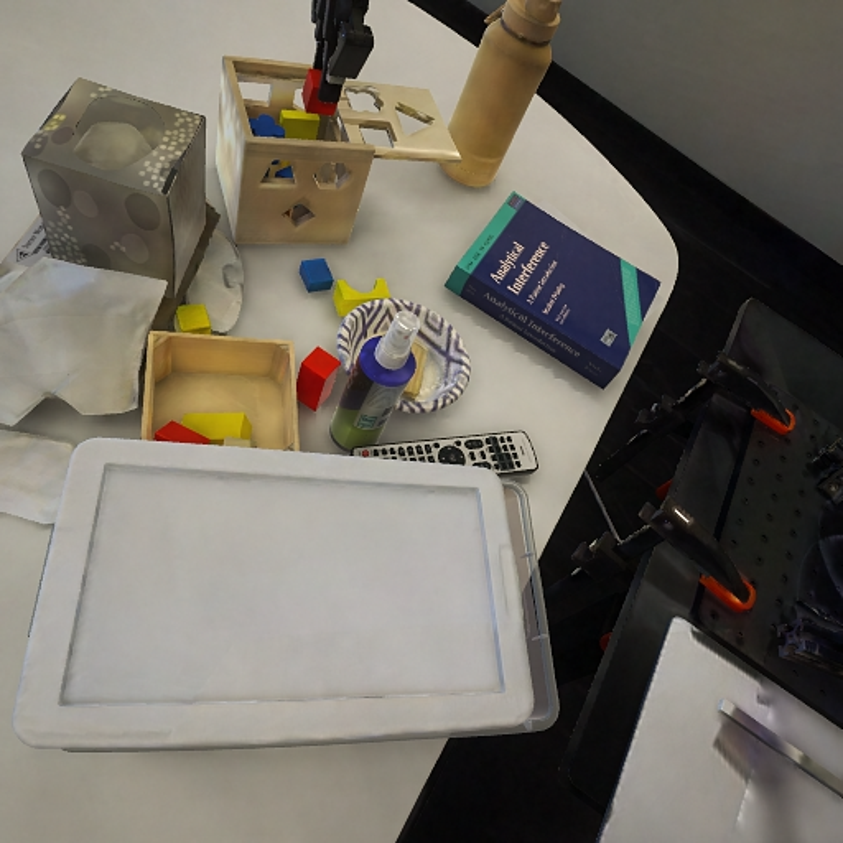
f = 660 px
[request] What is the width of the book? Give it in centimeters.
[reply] 23.5
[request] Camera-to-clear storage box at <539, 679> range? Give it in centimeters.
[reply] 50.6
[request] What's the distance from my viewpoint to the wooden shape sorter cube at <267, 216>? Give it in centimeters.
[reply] 74.5
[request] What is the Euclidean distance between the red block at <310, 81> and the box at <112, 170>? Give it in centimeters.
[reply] 23.9
